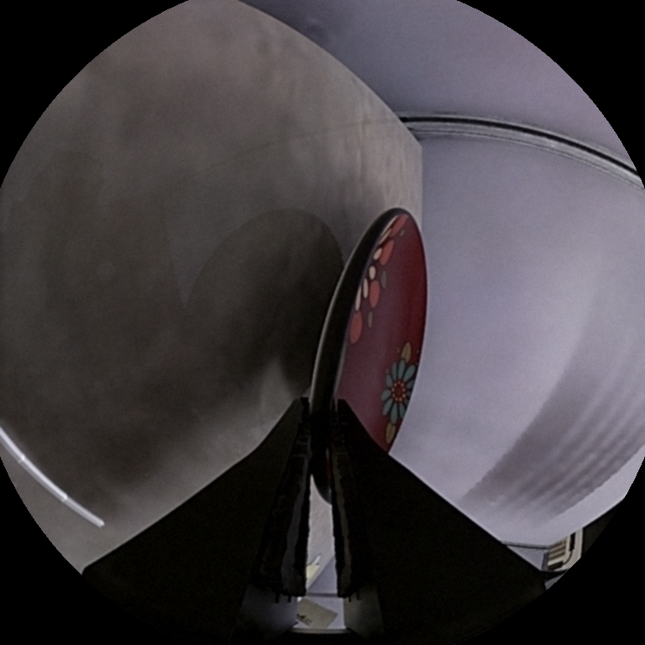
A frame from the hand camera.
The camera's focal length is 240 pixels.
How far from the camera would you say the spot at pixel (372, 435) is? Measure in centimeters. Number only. 14.6
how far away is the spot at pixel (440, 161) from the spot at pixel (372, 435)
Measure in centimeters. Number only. 36.1
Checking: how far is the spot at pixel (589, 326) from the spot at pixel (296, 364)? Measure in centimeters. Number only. 45.5
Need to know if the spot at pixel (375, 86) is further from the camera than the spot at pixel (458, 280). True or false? false
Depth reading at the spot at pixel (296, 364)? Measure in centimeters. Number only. 11.4
